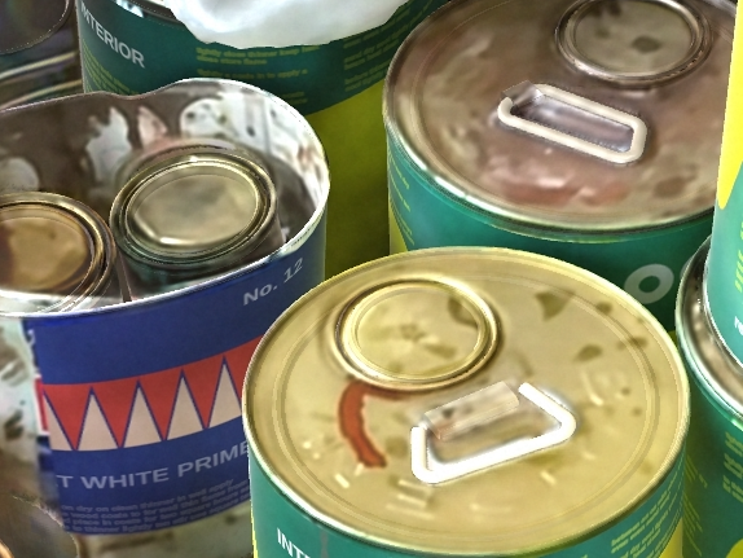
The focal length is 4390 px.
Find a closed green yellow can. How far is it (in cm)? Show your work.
Pixel: (493, 477)
Opposite edges: (242, 401), (691, 401)
Size in the image = 691 - 242 = 449 px
True size ≈ 17.0 cm
Depth = focal length * true size / size in the image = 4390 * 17.0 / 449 = 166.2 cm
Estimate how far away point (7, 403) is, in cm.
179.9
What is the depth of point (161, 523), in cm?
184.7
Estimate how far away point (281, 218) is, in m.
1.874
